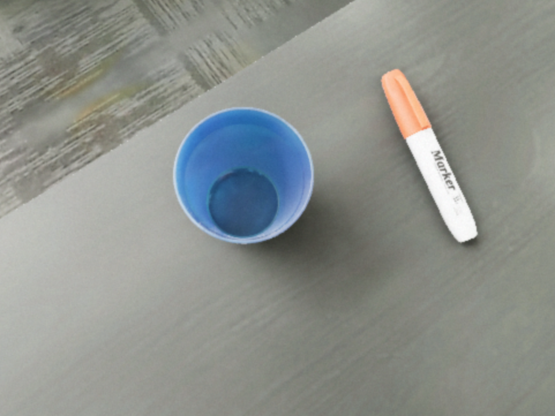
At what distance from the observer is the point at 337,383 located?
11.39 inches

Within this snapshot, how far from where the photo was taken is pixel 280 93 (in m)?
0.324

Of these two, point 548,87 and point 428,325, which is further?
point 548,87

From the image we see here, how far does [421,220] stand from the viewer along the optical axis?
0.315m

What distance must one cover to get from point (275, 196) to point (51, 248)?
0.514 ft

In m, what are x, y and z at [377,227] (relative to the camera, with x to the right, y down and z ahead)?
(0.073, 0.014, 0.311)

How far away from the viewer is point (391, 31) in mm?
342

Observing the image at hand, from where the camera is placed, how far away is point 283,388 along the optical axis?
0.286 meters

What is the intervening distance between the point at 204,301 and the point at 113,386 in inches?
3.06

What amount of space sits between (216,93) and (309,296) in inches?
6.48

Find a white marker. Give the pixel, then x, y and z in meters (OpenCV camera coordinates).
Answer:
(433, 154), at (0.113, -0.039, 0.307)

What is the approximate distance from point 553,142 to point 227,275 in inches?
10.83

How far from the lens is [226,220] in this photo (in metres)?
0.300

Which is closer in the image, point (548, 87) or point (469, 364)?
point (469, 364)

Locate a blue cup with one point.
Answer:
(255, 201)

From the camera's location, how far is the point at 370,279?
0.304 meters

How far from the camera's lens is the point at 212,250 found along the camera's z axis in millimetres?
298

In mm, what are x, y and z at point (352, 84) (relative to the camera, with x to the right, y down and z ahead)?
(58, -96, 330)

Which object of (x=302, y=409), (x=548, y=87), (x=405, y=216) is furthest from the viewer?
(x=548, y=87)
